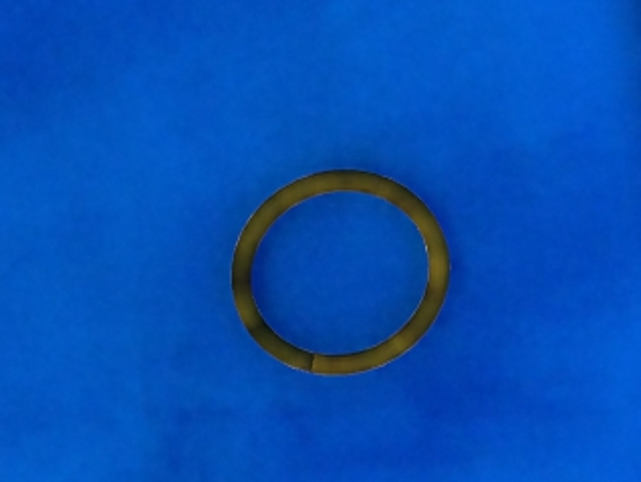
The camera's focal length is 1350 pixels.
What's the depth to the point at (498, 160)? 128 mm
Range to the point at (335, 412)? 135 mm
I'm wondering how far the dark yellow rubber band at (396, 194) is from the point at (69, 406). 38 mm
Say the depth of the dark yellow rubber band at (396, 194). 125 mm
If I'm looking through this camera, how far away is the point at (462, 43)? 124 mm
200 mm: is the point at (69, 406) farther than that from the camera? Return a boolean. false
